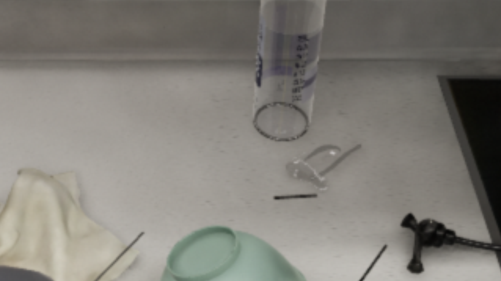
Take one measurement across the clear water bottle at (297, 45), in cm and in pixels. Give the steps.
Actual size ≈ 7.6 cm
Edge pixels: (257, 42), (320, 47)
Apparent size = sqrt((320 - 257)^2 + (47 - 42)^2) = 63 px
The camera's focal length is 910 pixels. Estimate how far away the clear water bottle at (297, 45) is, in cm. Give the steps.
Depth = focal length * actual size / apparent size = 910 * 7.6 / 63 = 109.8 cm
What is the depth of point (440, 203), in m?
1.112
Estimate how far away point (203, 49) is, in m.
1.327
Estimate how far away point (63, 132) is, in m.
1.218
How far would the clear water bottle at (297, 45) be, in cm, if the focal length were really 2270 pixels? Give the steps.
Depth = focal length * actual size / apparent size = 2270 * 7.6 / 63 = 273.8 cm
